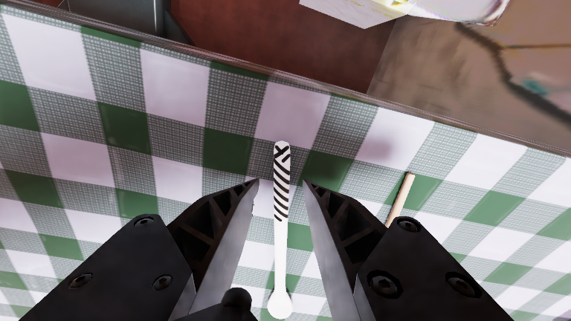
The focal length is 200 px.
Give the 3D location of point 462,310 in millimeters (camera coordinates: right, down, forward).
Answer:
(30, 26, 34)

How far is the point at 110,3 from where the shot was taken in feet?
1.840

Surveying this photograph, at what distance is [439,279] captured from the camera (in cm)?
4.0

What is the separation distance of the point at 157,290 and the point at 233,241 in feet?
0.110

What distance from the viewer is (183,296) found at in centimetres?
3.7

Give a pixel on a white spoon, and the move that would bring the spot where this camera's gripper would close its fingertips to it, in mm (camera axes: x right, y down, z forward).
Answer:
(282, 303), offset (0, 121, 70)

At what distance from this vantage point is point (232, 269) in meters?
0.070

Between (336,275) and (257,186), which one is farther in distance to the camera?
(257,186)

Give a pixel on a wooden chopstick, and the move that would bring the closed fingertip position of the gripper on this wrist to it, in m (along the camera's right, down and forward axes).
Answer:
(396, 209), offset (0.076, 0.020, 0.017)

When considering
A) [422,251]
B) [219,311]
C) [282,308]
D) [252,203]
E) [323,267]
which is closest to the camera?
[219,311]

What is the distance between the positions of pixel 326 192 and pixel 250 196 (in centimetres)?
3.5

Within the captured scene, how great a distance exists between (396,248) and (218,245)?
0.150 ft

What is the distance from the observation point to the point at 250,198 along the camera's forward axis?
0.309ft

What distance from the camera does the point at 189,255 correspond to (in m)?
0.066

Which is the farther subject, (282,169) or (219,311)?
(282,169)

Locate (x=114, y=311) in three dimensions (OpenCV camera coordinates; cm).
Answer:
(-2.8, 2.5, 3.3)

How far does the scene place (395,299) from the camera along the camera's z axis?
0.118ft

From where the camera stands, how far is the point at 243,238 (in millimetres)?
84

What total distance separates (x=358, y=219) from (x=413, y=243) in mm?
25
